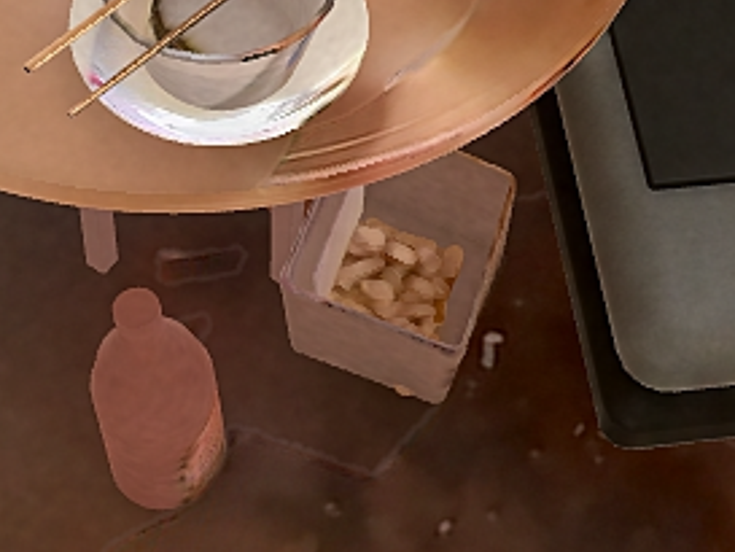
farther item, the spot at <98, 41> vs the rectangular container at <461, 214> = rectangular container at <461, 214>
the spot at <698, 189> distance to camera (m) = 1.57
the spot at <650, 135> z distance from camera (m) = 1.58
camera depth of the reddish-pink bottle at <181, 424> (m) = 1.54
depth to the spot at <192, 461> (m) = 1.60
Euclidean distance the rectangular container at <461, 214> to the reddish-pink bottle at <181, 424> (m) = 0.34
